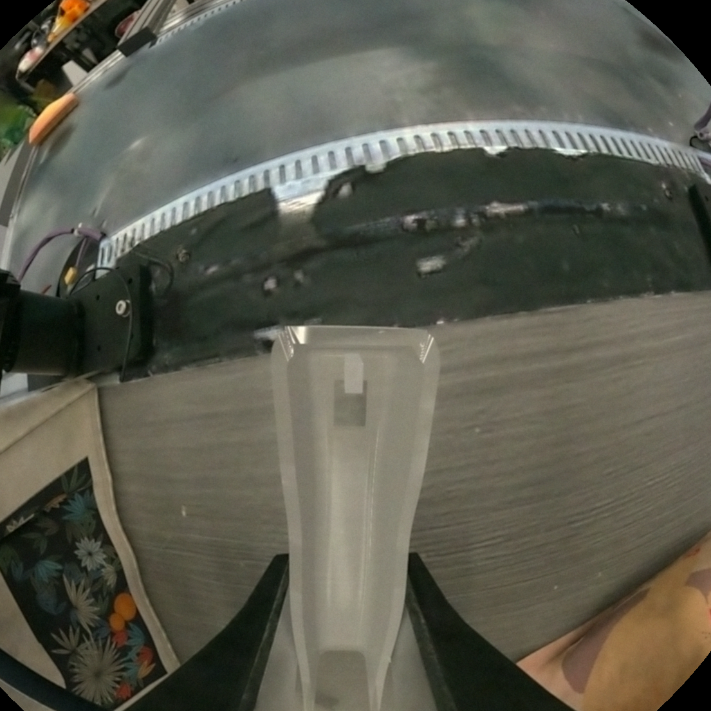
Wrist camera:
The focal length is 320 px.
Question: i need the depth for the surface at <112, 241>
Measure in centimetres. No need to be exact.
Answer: 21

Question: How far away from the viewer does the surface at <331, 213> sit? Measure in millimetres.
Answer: 171

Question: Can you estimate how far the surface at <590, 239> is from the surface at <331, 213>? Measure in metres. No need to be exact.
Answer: 0.15

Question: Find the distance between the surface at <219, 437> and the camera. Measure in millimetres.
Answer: 178

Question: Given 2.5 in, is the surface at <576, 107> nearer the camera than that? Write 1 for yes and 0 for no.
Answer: 0

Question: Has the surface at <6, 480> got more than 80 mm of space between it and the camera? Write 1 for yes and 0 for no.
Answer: 1

